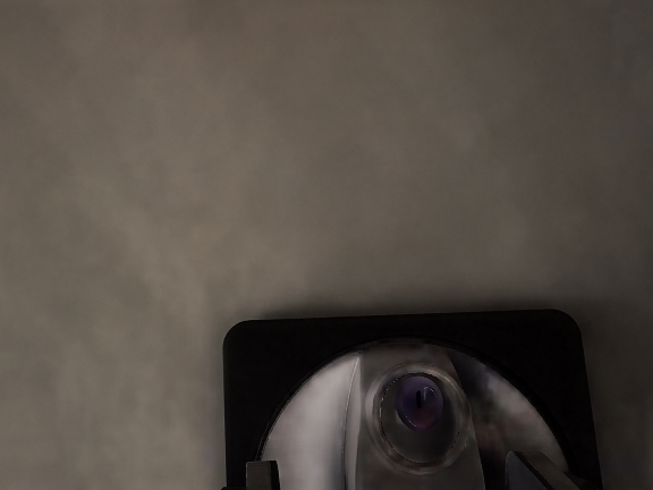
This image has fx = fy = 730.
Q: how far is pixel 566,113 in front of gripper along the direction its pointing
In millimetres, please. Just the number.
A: 41
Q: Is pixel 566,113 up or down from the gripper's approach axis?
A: up
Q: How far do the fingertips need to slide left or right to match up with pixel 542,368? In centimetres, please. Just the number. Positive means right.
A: 3.9
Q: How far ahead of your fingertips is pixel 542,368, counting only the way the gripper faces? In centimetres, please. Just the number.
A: 1.4
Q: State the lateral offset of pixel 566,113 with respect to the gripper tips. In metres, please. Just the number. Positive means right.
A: 0.053
